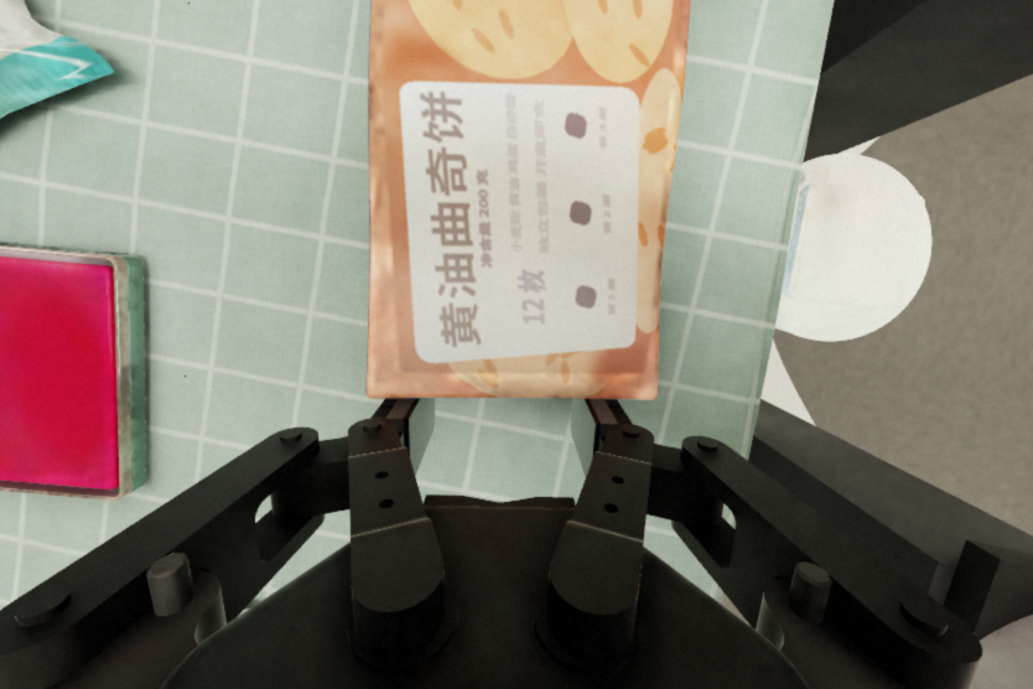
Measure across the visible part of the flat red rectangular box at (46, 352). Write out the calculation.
Actual size ≈ 12.2 cm
Endpoints: (45, 249), (48, 494)
Size in the image = √((48 - 45)² + (494 - 249)²) = 245 px
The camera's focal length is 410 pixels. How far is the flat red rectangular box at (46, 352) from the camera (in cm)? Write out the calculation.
Depth = focal length × actual size / size in the image = 410 × 12.2 / 245 = 20.4 cm
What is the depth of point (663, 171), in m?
0.128
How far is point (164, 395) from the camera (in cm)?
21.4
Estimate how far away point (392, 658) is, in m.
0.052
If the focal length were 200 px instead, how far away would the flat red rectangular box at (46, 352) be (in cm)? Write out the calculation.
Depth = focal length × actual size / size in the image = 200 × 12.2 / 245 = 10.0 cm
